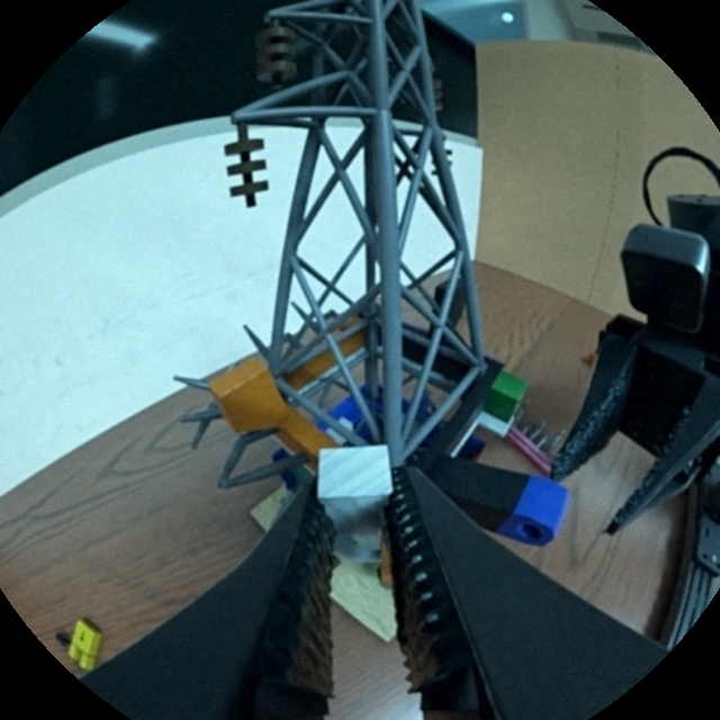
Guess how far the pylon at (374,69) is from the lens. 5.7cm
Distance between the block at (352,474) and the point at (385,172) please 8.0cm
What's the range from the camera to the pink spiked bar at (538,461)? 30.0cm
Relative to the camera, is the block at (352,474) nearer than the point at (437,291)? yes
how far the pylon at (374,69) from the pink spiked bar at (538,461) 38.7cm
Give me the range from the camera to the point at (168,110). 32.1cm
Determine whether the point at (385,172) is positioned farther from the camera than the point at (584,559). no
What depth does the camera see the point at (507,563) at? 2.8cm
